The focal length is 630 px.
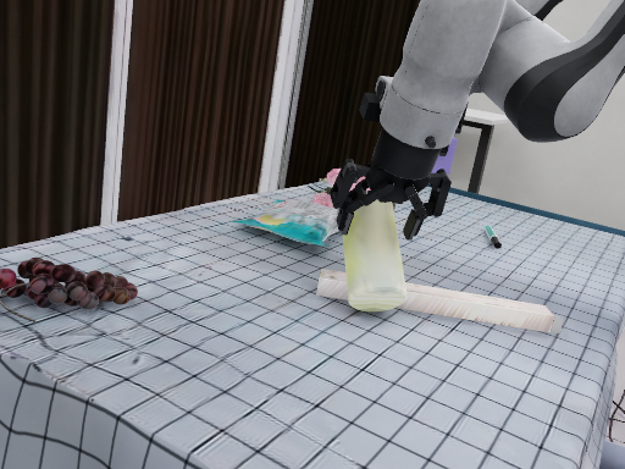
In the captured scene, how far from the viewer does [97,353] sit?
622 mm

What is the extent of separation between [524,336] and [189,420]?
48.4 cm

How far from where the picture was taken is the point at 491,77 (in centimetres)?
67.3

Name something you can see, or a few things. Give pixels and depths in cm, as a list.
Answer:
- snack bag (275, 220): 107.3 cm
- yellow green cylinder (385, 290): 77.0 cm
- long white cardboard box (460, 299): 85.0 cm

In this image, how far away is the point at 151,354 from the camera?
0.636m

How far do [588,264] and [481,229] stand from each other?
23.3 cm

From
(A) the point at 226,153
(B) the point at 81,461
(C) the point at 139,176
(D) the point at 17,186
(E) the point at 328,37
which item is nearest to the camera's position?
(B) the point at 81,461

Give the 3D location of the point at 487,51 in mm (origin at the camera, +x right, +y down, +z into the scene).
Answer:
(182, -189, 652)

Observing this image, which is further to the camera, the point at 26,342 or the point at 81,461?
the point at 26,342

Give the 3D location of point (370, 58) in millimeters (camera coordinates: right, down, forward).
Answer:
(186, -565, 2013)

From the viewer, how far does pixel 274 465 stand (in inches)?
19.69

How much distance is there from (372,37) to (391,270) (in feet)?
4.557

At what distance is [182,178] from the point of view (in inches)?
49.13

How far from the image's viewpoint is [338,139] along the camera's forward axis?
2.072m

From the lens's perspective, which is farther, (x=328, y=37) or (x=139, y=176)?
(x=328, y=37)

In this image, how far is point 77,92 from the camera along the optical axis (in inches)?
36.98

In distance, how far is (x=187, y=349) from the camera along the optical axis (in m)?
0.657

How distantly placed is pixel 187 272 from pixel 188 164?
0.443 m
